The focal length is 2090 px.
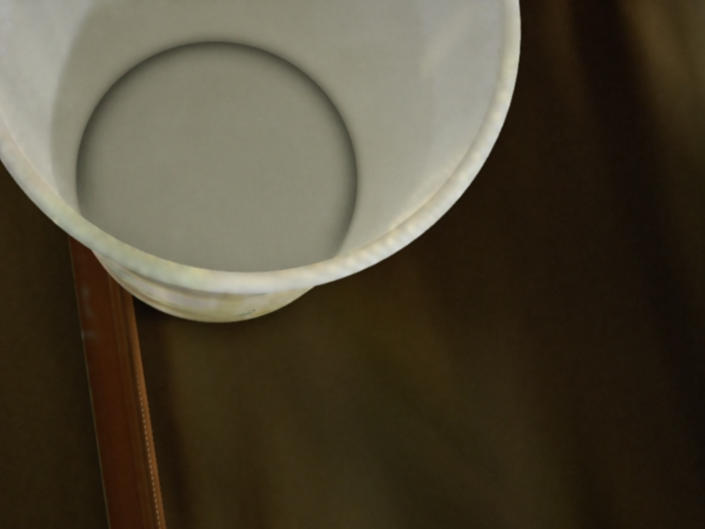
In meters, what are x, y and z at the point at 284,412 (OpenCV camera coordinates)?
(-0.014, 0.031, 0.434)

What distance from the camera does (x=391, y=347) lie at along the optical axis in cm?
43.9

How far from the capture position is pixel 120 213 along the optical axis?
1.419ft

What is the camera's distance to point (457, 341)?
17.37 inches

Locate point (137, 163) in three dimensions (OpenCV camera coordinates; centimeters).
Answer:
(-4.5, -2.1, 43.5)

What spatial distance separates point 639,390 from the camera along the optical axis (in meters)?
0.444

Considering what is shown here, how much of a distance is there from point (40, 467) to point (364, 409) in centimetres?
36.6

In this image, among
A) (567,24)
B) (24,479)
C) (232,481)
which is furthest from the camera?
(24,479)

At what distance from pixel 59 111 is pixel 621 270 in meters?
0.126

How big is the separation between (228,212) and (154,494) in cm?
6.0

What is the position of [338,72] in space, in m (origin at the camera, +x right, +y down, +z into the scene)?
(-0.003, -0.040, 0.430)

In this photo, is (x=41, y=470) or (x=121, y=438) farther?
(x=41, y=470)

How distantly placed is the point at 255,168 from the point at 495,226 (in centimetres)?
5.3

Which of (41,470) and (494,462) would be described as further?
(41,470)

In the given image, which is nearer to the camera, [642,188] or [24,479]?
[642,188]

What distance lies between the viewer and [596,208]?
45.1 centimetres

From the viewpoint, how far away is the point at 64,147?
0.416 metres

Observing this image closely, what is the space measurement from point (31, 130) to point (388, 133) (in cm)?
7.6

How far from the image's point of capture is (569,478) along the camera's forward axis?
1.437 ft

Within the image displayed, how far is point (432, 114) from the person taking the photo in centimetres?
37.9

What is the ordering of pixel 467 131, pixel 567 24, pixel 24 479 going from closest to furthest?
pixel 467 131 → pixel 567 24 → pixel 24 479

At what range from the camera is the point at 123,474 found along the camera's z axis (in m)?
0.441

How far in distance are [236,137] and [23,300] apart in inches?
14.53
